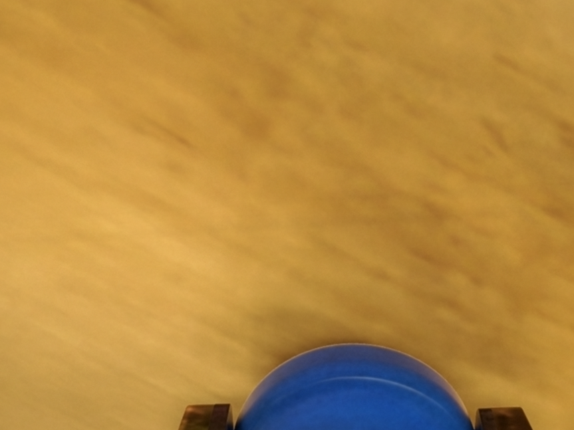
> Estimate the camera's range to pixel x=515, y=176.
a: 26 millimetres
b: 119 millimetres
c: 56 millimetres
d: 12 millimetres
b
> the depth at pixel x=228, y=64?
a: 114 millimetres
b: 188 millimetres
a
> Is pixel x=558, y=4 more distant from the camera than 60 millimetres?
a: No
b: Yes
b
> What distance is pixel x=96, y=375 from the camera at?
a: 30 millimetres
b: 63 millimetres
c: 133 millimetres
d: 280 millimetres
c
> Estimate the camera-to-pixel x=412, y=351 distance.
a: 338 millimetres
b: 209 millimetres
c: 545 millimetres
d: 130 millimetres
d
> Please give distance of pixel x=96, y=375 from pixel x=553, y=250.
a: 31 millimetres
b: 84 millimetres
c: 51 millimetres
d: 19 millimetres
b
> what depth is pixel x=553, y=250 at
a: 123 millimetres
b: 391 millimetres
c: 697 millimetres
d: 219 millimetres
a
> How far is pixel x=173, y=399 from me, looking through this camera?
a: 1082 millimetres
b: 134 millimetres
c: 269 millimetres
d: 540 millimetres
b
